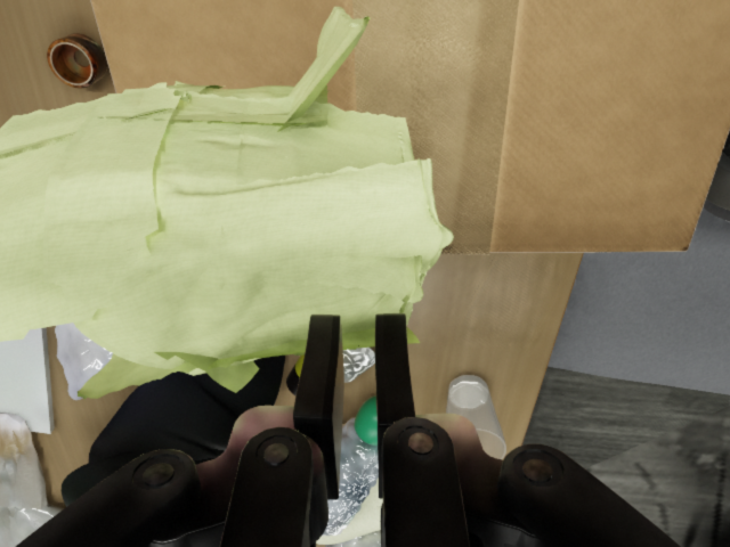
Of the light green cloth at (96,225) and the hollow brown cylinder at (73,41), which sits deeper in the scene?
The hollow brown cylinder.
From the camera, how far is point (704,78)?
Around 302 mm.
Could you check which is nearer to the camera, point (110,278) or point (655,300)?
Point (110,278).
